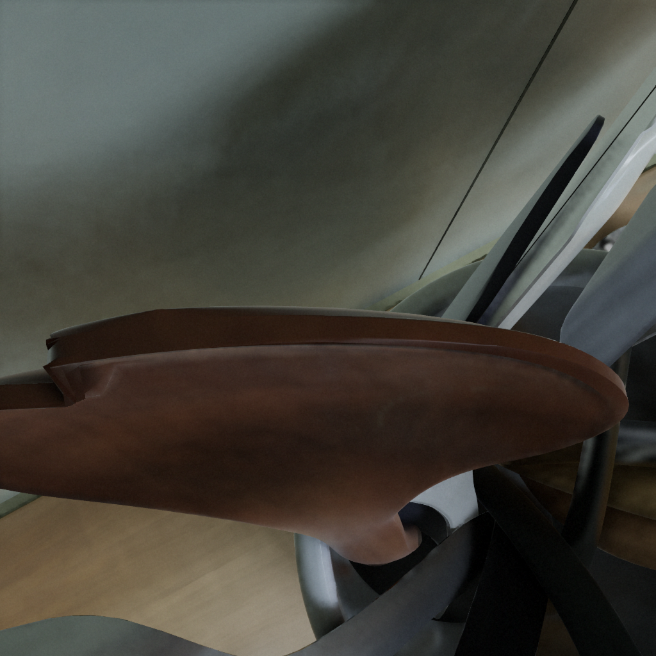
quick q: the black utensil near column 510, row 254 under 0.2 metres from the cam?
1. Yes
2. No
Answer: 1
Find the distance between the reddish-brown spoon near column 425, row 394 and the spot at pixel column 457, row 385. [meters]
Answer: 0.006 metres.
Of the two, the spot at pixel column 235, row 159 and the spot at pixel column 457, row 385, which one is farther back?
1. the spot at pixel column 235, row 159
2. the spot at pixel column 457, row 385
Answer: 1
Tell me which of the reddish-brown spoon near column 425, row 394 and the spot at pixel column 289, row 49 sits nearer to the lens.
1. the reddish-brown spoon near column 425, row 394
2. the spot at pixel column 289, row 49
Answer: 1
